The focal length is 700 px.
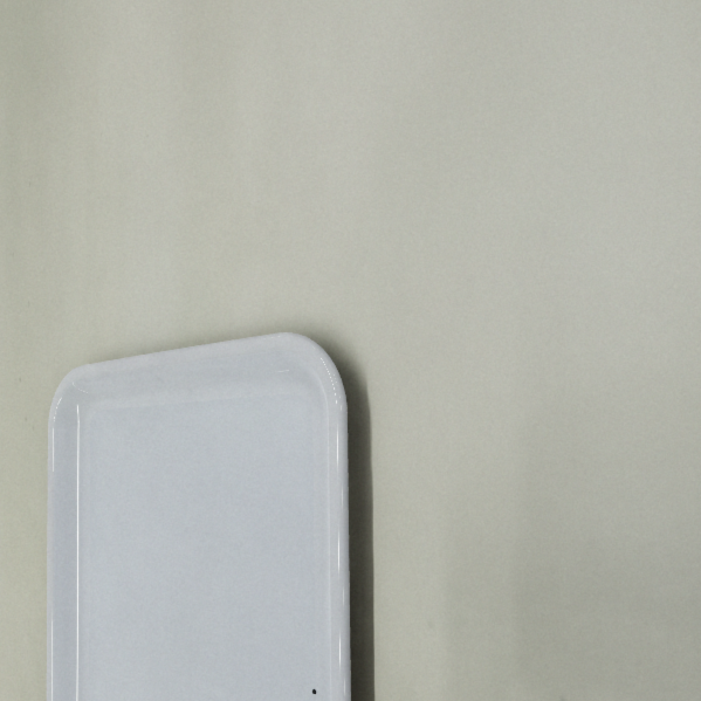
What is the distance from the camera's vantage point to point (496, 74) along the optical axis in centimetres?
23.5

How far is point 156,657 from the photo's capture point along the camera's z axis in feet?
0.99

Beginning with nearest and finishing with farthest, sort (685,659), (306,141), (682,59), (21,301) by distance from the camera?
(685,659), (682,59), (306,141), (21,301)

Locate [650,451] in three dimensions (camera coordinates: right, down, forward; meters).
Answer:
(0.078, 0.028, 0.194)

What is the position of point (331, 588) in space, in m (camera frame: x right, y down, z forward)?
(-0.007, 0.082, 0.234)

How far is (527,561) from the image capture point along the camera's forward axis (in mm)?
210

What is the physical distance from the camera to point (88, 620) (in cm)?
33.5

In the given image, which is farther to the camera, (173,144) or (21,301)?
(21,301)

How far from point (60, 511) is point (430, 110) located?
25.8 centimetres

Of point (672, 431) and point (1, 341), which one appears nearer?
point (672, 431)

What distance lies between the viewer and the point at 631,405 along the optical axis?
199 mm

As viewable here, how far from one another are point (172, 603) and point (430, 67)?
23.7 centimetres

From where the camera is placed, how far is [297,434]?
10.41 inches

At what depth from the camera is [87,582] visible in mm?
338

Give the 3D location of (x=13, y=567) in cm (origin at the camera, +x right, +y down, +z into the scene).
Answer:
(-20.2, 13.0, 39.0)

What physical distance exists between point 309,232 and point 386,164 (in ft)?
0.13

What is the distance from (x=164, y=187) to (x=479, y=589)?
23.0 centimetres

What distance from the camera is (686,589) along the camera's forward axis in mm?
185

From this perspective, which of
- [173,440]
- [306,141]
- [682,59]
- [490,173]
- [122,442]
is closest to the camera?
[682,59]

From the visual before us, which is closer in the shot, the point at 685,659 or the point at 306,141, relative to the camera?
the point at 685,659

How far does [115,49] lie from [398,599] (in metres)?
0.31

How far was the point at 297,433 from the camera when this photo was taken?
26.5cm
